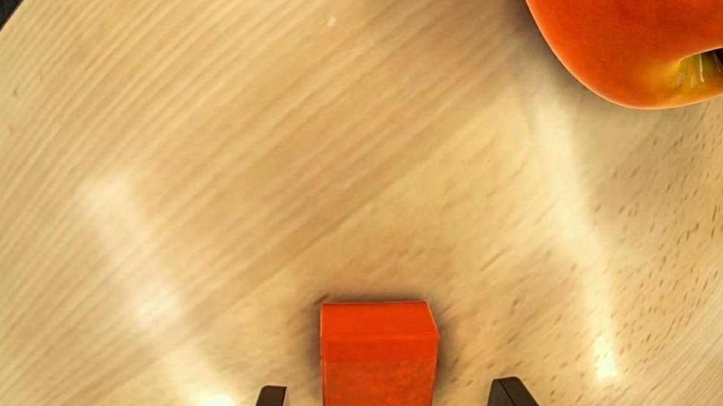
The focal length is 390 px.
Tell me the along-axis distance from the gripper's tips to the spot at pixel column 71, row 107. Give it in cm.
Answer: 0.9 centimetres
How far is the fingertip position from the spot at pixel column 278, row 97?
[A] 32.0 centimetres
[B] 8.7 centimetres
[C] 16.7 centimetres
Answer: [B]
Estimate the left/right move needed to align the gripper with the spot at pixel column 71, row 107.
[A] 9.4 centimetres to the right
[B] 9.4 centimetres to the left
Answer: [B]
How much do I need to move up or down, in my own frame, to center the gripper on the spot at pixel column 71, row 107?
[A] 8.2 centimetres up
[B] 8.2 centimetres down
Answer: [A]
